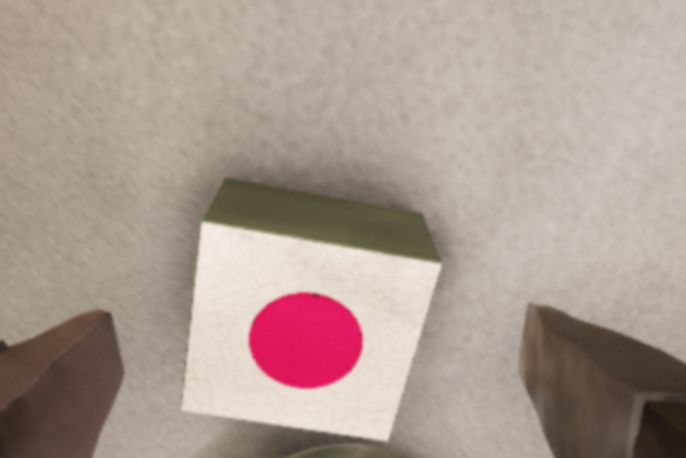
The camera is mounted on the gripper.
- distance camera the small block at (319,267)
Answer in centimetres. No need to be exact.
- 8cm
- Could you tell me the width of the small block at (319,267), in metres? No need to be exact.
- 0.04m
